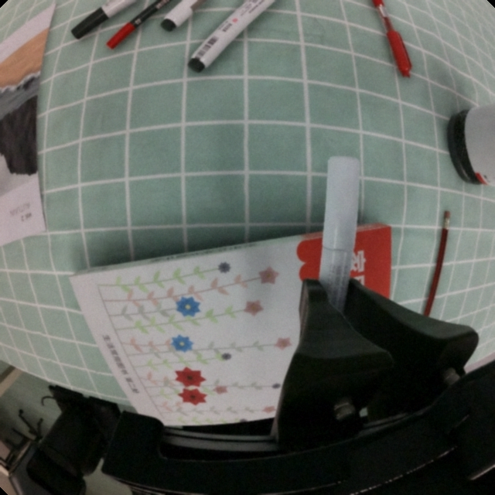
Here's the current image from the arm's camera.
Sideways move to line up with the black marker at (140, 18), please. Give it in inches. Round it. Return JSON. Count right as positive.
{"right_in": -5}
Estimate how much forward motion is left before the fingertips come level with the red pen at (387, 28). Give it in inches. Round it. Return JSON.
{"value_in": 4}
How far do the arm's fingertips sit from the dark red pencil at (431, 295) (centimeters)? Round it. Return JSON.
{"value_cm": 18}
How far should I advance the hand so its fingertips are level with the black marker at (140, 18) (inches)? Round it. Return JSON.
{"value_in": 3}
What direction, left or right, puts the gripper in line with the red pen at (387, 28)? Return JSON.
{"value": "right"}
